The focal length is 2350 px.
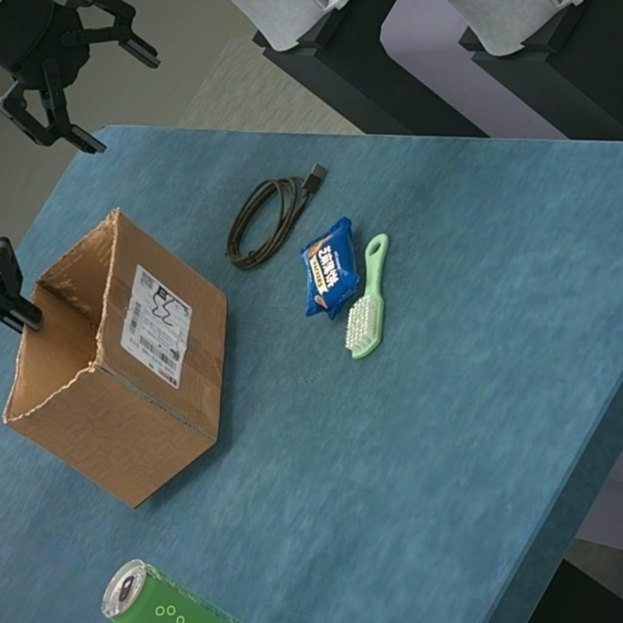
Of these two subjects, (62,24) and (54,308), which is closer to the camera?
(62,24)

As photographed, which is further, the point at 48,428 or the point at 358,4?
the point at 358,4

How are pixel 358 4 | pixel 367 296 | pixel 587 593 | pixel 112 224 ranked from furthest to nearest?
pixel 358 4 → pixel 112 224 → pixel 367 296 → pixel 587 593

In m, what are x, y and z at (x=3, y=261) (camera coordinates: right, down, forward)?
(-0.304, -0.049, 2.330)

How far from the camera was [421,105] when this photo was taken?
2739 mm

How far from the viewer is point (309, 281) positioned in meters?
2.272

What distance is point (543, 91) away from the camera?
2313 mm

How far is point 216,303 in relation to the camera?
7.925 ft

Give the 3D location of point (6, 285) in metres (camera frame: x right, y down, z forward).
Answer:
(-0.304, -0.026, 2.349)

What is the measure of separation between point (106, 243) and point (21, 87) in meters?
0.358

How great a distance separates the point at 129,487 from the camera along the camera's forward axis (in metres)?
2.309

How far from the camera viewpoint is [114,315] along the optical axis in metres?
2.260

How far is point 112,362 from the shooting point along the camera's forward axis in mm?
2221

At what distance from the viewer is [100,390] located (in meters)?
2.223

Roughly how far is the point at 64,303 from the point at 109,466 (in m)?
0.233

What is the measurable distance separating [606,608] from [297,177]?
2.228 ft

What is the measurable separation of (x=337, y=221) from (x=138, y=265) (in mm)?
203
